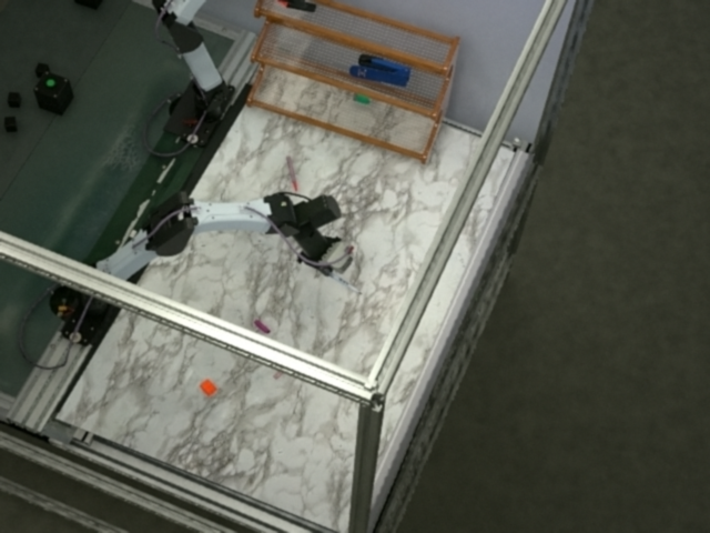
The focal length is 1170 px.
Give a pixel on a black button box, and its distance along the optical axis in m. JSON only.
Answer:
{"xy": [59, 87], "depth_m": 2.969}

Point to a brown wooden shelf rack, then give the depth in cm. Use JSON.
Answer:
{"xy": [302, 44], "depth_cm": 295.3}

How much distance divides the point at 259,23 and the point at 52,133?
620mm

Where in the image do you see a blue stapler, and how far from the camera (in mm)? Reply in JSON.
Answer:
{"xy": [383, 68], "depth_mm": 2897}

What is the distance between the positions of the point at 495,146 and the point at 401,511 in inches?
64.48

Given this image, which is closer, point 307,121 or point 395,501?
point 395,501

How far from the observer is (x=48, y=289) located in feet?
9.122

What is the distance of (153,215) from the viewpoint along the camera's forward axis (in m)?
2.516

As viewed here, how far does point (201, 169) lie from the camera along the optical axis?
9.726 ft

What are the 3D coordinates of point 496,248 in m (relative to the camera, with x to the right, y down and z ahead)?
(0.363, -0.047, 3.011)

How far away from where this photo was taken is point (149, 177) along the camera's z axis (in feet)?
9.662

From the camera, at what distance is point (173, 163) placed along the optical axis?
9.747 ft

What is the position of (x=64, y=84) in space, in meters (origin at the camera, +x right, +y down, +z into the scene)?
(-0.735, -0.459, 2.973)

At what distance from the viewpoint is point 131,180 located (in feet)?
9.644

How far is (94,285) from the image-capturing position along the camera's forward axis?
1644 millimetres

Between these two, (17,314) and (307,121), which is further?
(307,121)

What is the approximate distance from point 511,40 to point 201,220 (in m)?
0.877

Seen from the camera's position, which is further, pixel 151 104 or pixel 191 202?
pixel 151 104

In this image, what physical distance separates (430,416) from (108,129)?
3.614 ft

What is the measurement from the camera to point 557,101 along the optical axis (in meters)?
2.902
